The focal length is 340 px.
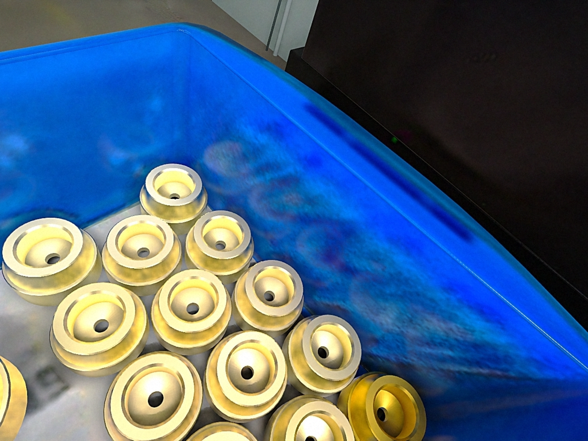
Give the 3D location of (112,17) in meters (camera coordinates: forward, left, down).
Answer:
(1.045, 0.563, -0.631)

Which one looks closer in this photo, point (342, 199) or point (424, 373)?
point (342, 199)

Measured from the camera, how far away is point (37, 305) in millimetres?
168

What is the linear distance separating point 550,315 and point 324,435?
0.357ft

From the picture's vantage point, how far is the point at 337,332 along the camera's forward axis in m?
0.182

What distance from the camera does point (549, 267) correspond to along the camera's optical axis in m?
0.250

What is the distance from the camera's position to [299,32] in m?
1.082

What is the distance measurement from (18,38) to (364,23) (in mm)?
1044

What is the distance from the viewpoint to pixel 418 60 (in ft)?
0.811

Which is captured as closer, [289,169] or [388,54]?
[289,169]

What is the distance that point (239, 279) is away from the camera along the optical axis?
0.622 feet

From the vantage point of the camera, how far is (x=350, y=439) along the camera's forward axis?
148mm

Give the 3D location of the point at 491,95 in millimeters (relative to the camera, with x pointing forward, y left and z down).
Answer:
(224, -132, -84)

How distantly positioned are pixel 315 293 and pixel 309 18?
1068mm

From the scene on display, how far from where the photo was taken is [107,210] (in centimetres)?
20.7

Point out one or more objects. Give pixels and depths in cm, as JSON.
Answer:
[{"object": "brass fitting", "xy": [257, 394], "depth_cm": 14.8}]

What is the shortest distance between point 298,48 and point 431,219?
0.266m

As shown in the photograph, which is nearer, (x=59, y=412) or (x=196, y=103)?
(x=59, y=412)
